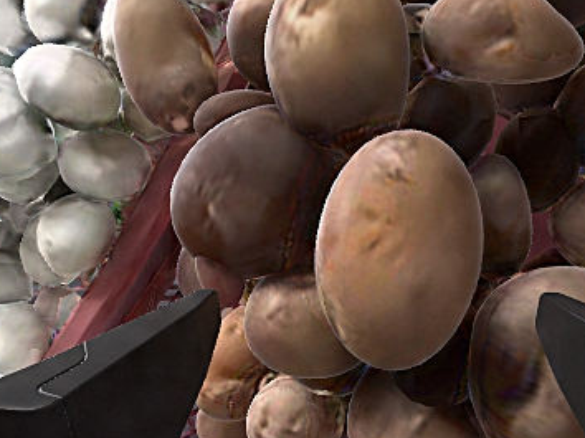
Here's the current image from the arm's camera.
[request] Say the depth of the potato near (422, 293).
(1) 76 mm
(2) 41 mm
(3) 258 mm
(4) 140 mm
[reply] (4) 140 mm
[request] Checking: how far is point (539, 248) from my camera right now?
(1) 134 mm
(2) 270 mm
[reply] (2) 270 mm
[request] Please tell me the depth of point (268, 410) as seen from the camera.
(1) 474 mm
(2) 235 mm
[reply] (2) 235 mm
